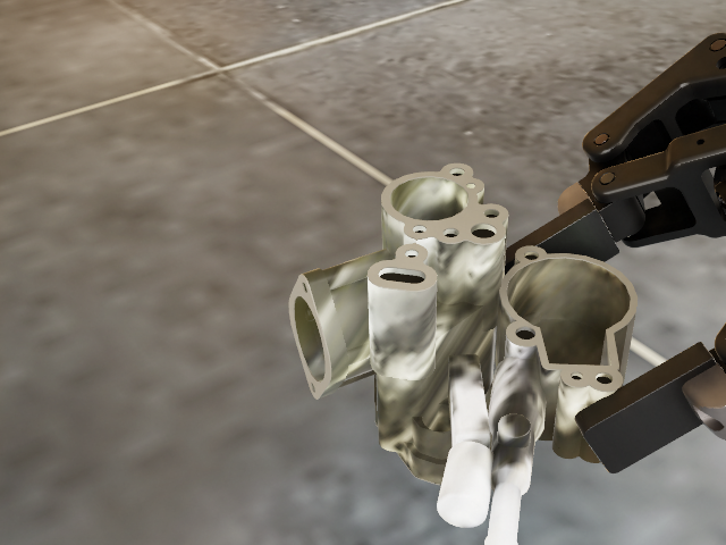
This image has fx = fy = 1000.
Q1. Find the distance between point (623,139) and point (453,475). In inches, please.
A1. 5.1 in

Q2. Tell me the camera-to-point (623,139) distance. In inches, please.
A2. 12.3 in

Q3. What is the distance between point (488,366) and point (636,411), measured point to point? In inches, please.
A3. 2.5 in

